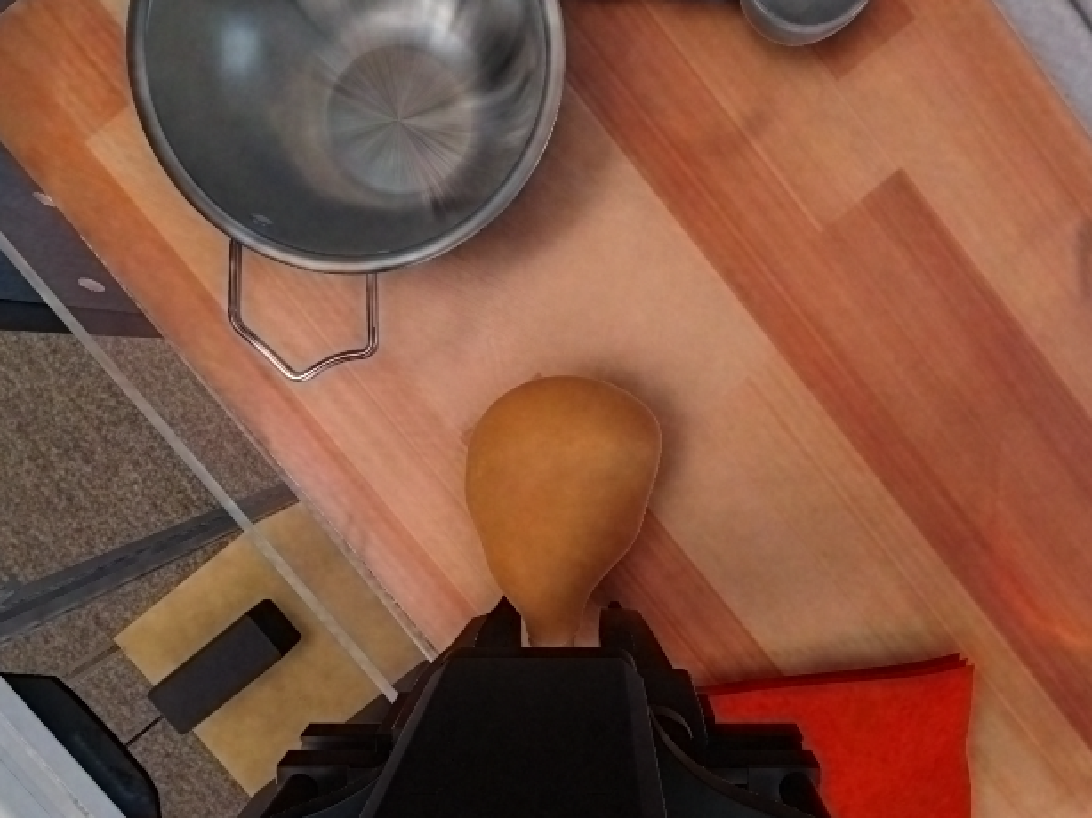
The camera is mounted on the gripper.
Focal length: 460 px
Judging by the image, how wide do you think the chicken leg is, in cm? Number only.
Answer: 4.4
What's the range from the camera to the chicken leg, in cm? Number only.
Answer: 10.0
